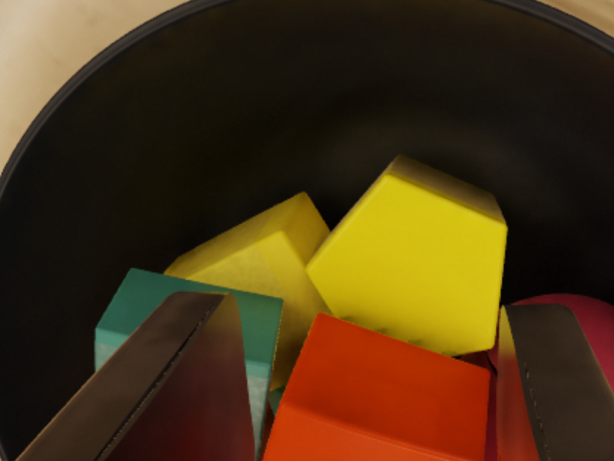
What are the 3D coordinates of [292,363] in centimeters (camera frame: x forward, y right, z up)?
(15.1, -0.4, -2.9)

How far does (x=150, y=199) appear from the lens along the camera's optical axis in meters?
0.166

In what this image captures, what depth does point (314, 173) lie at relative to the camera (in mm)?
173

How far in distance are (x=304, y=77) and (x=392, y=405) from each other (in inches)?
2.87

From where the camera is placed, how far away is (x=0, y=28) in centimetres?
18.8

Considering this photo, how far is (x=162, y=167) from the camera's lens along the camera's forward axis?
0.526ft

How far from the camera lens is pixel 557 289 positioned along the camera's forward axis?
168mm

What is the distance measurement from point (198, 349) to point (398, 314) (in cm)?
8.3

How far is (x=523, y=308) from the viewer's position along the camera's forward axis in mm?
60

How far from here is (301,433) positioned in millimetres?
114

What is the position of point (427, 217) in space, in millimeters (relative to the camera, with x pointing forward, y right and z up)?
(130, 23, 2)

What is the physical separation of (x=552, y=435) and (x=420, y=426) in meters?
0.077

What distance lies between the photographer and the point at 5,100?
0.194 meters

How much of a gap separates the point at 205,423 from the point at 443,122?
116mm

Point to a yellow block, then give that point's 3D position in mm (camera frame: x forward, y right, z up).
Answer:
(421, 237), at (131, 22, -1)
